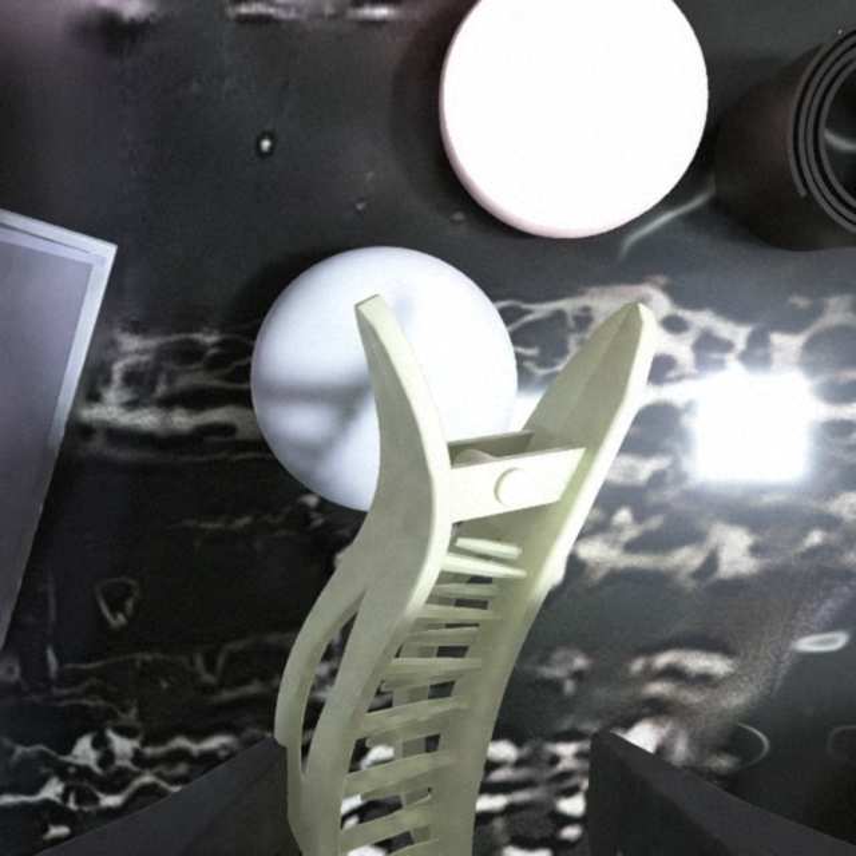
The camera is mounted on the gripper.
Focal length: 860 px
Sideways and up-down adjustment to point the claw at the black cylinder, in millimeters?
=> 69 right and 70 up
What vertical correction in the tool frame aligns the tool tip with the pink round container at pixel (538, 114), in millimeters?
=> 89 up
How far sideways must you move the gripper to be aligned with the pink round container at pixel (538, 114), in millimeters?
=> 19 right
